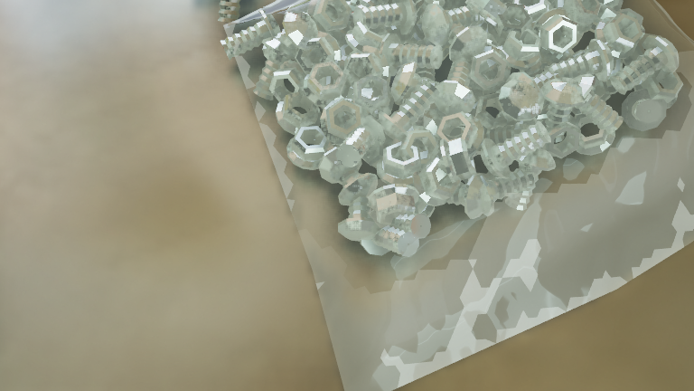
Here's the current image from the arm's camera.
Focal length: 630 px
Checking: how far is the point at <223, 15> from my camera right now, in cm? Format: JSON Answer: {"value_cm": 16.0}
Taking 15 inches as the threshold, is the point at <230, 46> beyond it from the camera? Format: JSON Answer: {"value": false}
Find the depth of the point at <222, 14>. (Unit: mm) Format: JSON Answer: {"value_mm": 160}
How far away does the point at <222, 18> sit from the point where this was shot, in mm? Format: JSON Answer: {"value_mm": 160}
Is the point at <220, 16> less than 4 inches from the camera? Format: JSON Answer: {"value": false}
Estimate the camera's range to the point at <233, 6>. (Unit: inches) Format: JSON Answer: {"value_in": 6.3}
